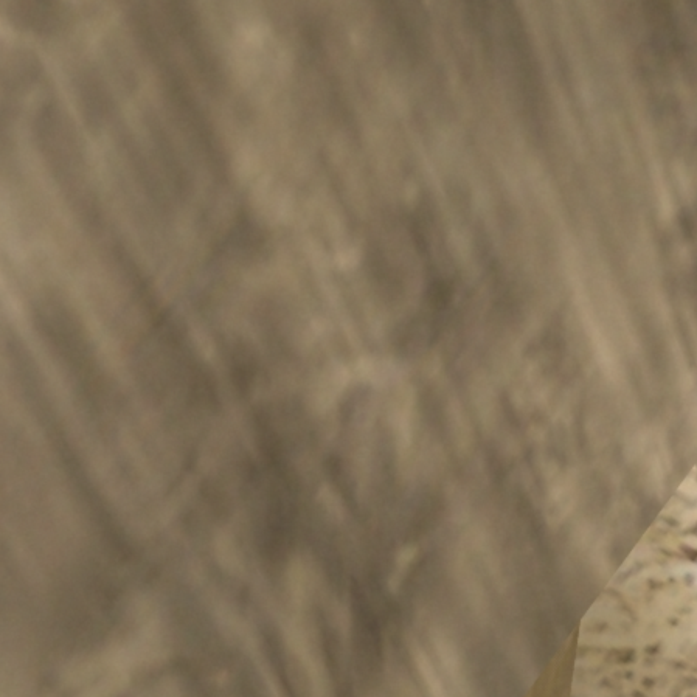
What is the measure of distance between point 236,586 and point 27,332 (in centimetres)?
7.4

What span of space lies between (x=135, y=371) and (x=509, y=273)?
0.293 ft

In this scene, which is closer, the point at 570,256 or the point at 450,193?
the point at 450,193

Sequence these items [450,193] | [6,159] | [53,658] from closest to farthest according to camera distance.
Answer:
[6,159] < [53,658] < [450,193]

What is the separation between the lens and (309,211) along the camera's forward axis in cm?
48.1

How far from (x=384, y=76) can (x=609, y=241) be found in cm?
7.8

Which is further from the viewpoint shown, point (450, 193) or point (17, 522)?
point (450, 193)

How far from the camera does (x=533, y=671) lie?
0.57 metres

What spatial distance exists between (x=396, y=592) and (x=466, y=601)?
0.071 feet

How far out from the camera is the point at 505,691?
569mm

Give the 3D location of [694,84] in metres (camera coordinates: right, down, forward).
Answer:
(0.061, -0.046, 0.552)

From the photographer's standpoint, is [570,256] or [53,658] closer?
[53,658]

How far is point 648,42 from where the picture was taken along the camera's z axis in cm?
53.7

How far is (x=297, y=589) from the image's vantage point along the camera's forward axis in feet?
1.67

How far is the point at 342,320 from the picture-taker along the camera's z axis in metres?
0.50

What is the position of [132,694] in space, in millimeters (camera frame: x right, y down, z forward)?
(-33, 53, 485)

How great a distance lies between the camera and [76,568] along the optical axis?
465 mm

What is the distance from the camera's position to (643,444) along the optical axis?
578 millimetres

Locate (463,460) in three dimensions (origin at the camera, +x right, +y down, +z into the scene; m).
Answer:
(0.019, 0.019, 0.534)

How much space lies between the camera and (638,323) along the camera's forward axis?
56.3 cm

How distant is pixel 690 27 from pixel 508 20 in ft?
0.17

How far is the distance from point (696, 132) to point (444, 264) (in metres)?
0.07

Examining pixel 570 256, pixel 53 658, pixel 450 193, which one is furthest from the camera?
pixel 570 256
